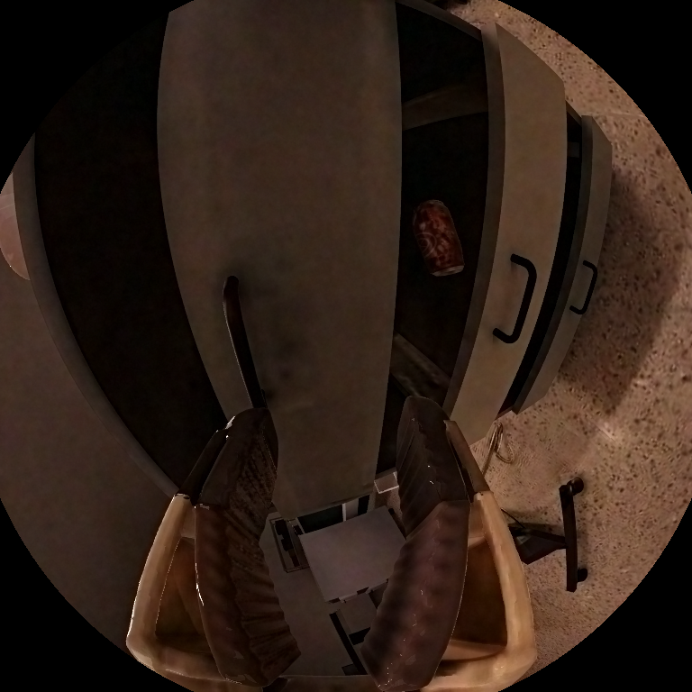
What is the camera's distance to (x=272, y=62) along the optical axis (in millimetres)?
74

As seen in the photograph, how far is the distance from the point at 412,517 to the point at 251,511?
0.049m

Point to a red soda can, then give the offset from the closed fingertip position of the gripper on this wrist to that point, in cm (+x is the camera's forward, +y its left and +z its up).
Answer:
[441, 229], offset (25.6, -15.1, 20.6)

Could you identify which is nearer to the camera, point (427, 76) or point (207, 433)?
point (427, 76)

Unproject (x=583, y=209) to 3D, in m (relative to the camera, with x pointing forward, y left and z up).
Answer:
(0.240, -0.364, 0.209)

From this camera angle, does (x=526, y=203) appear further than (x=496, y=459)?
No

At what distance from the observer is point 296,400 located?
0.200 m

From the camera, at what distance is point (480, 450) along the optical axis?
2.999 feet

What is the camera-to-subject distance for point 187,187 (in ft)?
0.323

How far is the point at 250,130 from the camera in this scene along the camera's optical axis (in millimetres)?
95

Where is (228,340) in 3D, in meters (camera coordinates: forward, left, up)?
(0.152, 0.074, 0.004)

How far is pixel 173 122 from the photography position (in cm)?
7.5

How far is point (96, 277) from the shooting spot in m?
0.137

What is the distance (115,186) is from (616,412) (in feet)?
3.241

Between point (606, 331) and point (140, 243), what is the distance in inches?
35.10

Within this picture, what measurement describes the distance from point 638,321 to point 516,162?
53.0 cm

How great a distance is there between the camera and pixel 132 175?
18.3cm

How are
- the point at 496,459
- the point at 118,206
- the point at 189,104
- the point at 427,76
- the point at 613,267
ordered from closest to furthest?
the point at 189,104
the point at 118,206
the point at 427,76
the point at 613,267
the point at 496,459
